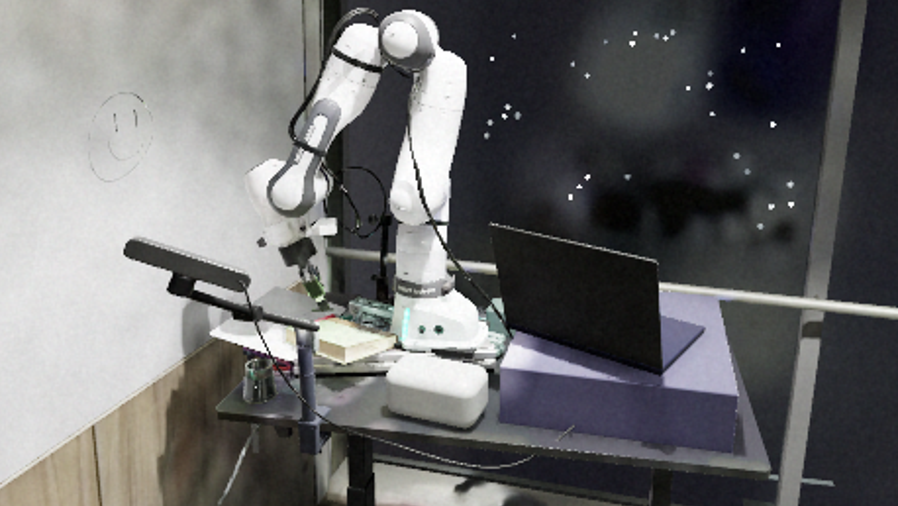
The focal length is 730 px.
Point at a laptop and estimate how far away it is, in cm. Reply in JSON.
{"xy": [598, 310], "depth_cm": 137.6}
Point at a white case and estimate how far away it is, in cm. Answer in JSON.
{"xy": [412, 397], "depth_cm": 138.9}
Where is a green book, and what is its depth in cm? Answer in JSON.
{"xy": [334, 338], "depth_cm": 154.0}
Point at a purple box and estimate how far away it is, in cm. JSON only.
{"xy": [675, 414], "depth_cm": 133.3}
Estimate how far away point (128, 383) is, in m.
1.598
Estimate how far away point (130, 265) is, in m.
1.574
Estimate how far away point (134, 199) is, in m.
1.570
